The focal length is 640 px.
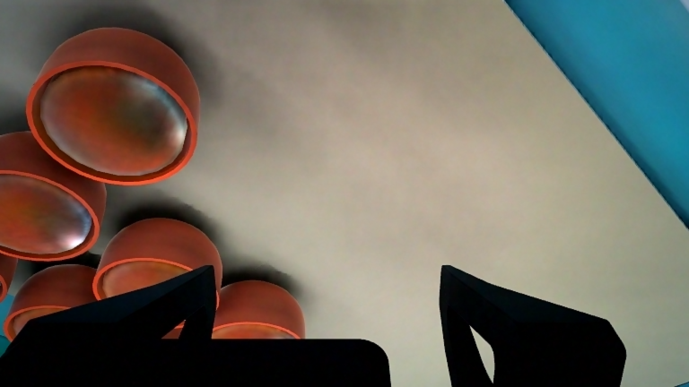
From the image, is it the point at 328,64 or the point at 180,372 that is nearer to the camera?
the point at 180,372

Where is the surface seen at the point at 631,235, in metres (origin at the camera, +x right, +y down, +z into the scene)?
(0.139, 0.020, 0.309)

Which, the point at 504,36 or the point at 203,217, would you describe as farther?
the point at 203,217

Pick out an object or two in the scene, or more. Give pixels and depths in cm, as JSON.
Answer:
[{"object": "round orange container", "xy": [135, 138], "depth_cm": 22.2}]

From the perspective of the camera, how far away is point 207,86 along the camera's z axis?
0.249 m

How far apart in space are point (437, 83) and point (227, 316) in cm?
15.0

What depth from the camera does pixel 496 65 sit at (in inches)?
9.48

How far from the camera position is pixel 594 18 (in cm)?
23.0

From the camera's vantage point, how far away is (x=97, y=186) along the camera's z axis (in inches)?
10.20

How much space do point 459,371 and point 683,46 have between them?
154 mm

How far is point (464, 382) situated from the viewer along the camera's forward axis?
17.1cm

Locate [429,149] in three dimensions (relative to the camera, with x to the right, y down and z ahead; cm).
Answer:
(3.6, -1.9, 27.1)

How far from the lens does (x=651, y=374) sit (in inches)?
15.94

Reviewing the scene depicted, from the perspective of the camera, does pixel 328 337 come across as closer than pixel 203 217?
No

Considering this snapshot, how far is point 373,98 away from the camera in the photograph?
0.827 ft

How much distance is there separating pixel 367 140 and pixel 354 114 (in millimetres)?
15

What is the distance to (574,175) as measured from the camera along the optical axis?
28.1 cm

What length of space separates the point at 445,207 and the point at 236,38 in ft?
0.409
